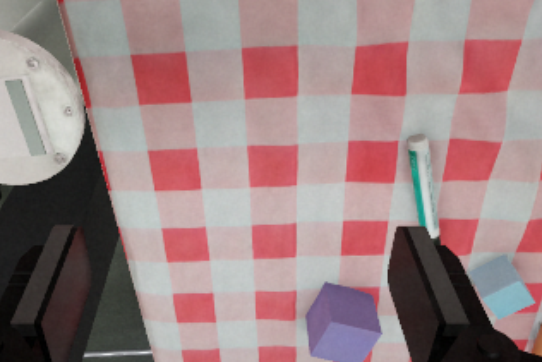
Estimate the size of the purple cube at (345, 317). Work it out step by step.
Actual size ≈ 7.1 cm
Edges: (335, 361), (352, 288)
Apparent size = √((352 - 335)² + (361 - 288)²) = 75 px
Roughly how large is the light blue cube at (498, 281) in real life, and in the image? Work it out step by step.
Actual size ≈ 5.0 cm
Edges: (488, 261), (514, 312)
Apparent size = √((514 - 488)² + (312 - 261)²) = 57 px
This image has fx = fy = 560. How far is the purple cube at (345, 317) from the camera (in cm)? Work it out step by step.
Depth = focal length × actual size / apparent size = 560 × 7.1 / 75 = 53.0 cm
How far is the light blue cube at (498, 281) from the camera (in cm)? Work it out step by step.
Depth = focal length × actual size / apparent size = 560 × 5.0 / 57 = 49.1 cm
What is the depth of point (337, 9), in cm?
38.4
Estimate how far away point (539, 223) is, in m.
0.494
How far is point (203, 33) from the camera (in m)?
0.401
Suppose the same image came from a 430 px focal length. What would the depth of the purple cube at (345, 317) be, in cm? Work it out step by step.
Depth = focal length × actual size / apparent size = 430 × 7.1 / 75 = 40.7 cm
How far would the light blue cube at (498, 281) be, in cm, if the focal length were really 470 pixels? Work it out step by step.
Depth = focal length × actual size / apparent size = 470 × 5.0 / 57 = 41.2 cm
